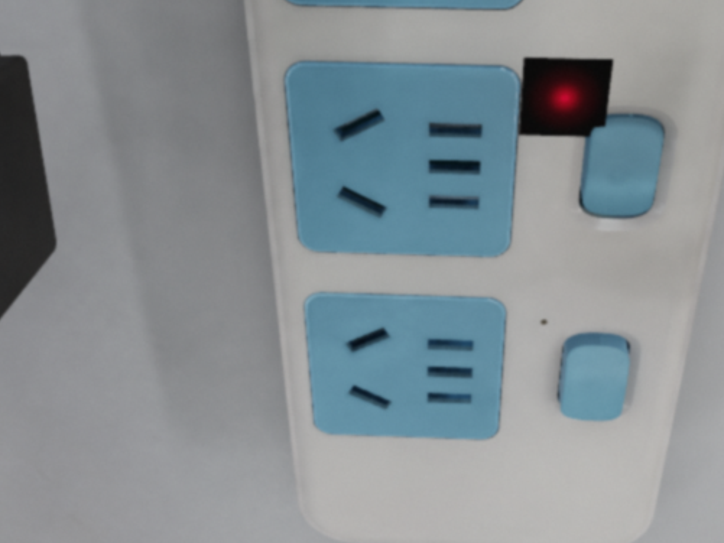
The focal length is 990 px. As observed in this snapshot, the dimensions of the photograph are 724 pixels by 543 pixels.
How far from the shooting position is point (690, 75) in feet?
0.442

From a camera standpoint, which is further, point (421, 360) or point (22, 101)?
point (421, 360)

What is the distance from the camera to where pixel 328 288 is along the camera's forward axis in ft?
0.539

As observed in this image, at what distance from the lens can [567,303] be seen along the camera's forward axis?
16.2 cm

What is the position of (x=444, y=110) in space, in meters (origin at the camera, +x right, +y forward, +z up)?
(0.012, 0.142, 0.023)

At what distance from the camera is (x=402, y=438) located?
18.4 centimetres

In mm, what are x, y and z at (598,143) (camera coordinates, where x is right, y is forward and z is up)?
(35, 142, 19)

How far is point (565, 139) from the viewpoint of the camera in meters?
0.143

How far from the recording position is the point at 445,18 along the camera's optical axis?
5.25 inches

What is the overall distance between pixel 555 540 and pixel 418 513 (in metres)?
0.028

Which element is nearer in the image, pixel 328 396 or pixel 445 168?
pixel 445 168

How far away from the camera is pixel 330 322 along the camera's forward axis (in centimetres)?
16.9

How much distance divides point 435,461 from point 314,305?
0.042m

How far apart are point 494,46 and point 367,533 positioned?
0.108m

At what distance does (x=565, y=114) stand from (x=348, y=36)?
33 mm

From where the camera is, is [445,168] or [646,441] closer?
[445,168]

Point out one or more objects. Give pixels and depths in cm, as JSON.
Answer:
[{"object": "white power strip", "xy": [453, 7], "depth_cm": 13.3}]

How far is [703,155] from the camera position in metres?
0.142
